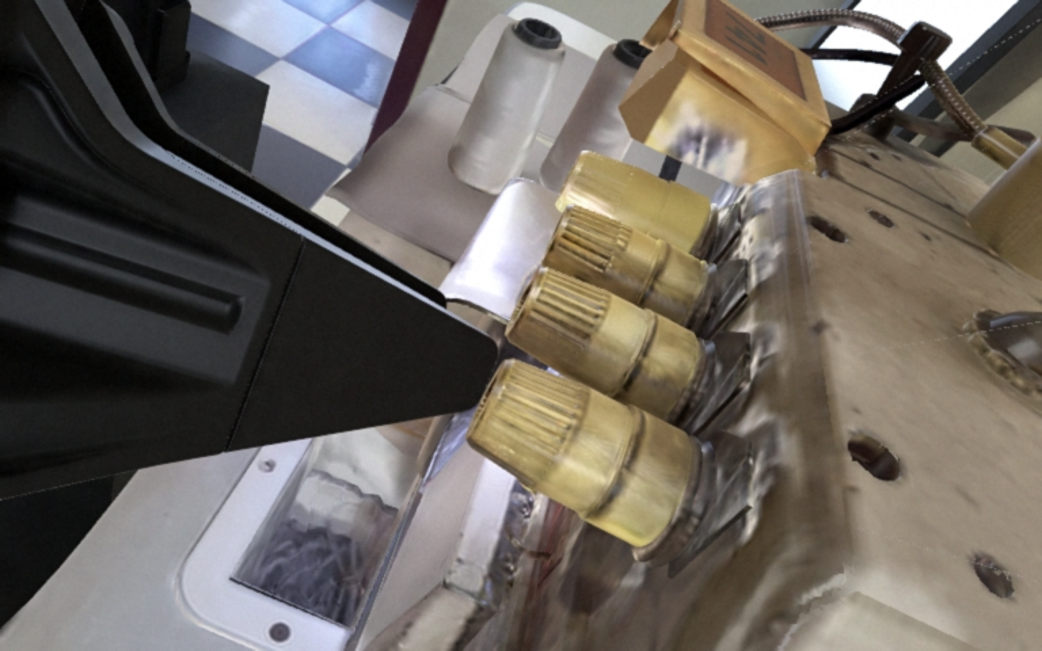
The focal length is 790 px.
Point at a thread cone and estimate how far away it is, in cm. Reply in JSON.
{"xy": [499, 133], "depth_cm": 51.4}
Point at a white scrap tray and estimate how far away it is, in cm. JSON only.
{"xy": [350, 453], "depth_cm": 38.4}
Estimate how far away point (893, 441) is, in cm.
12.7
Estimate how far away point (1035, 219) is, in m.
0.20
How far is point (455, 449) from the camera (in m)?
0.30
